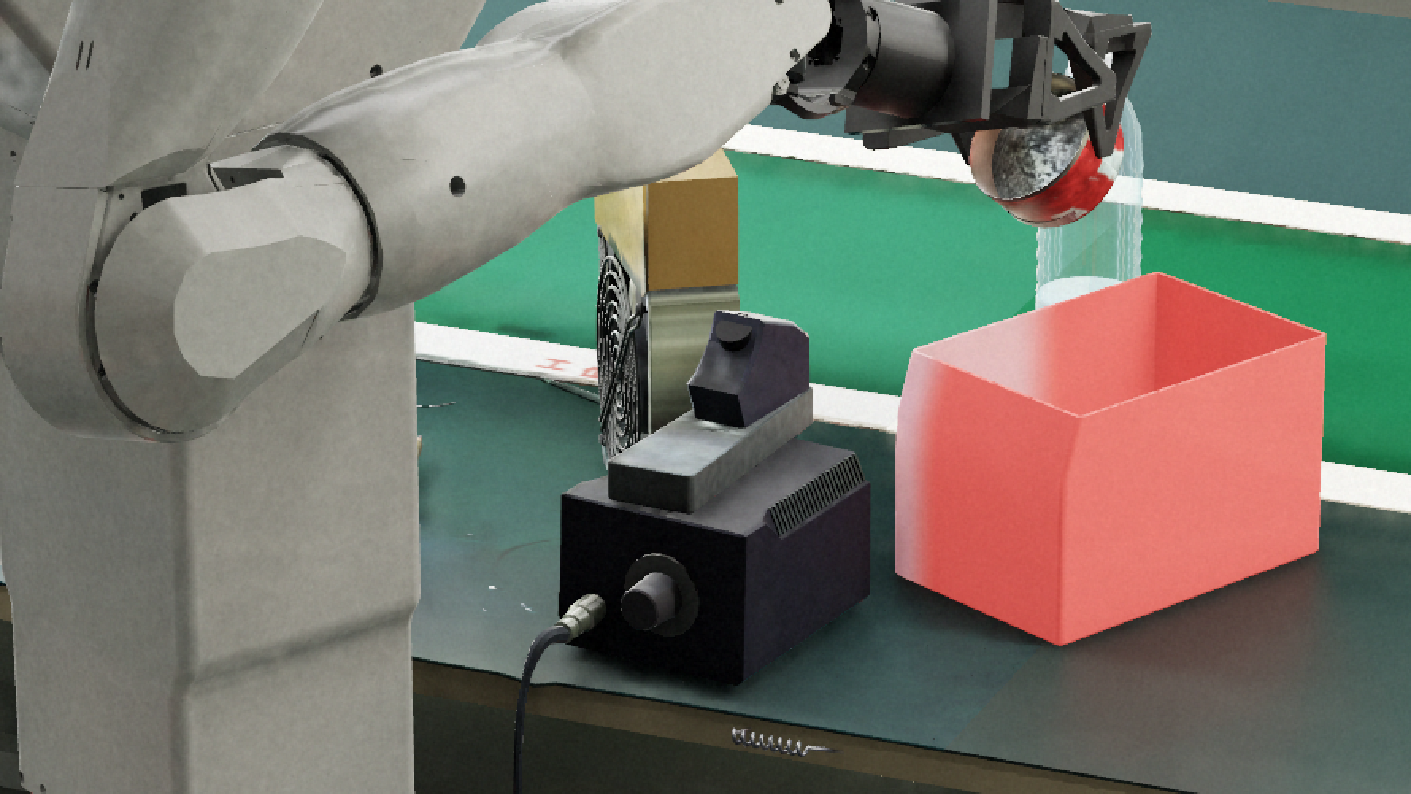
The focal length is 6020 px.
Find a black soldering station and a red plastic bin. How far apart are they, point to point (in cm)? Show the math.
Black soldering station: at (738, 616), depth ≈ 329.5 cm
Red plastic bin: at (1053, 491), depth ≈ 334.5 cm
Difference across the image ≈ 18.6 cm
Depth difference = 334.5 − 329.5 = 5.0 cm
Total distance = √(difference across the image² + depth difference²) = √(18.6² + 5.0²) = 19.3 cm
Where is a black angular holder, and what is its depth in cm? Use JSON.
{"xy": [740, 372], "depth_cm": 335.7}
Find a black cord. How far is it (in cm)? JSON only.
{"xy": [535, 651], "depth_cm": 329.6}
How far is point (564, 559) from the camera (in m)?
3.35
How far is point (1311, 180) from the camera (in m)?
4.11
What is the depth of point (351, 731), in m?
3.23
